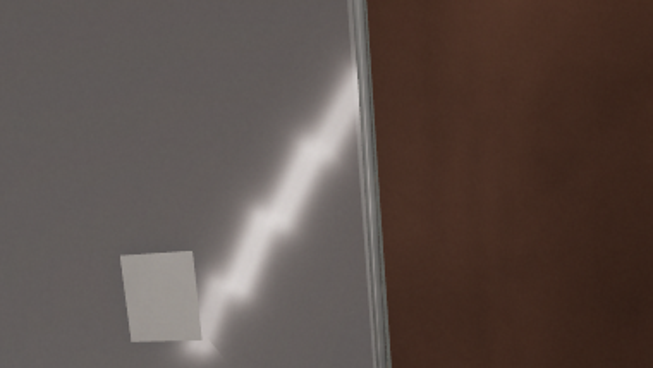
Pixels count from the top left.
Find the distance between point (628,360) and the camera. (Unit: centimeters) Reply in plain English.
Looks like 34.8 cm.
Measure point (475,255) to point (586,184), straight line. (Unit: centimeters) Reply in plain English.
Close to 5.9 cm.
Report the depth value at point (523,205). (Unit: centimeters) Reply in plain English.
Close to 35.0 cm.
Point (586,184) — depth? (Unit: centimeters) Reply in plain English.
About 34.4 cm from the camera.
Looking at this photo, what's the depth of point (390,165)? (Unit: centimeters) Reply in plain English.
I'd say 36.0 cm.
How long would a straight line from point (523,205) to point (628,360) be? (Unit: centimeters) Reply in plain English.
It's about 8.7 cm.
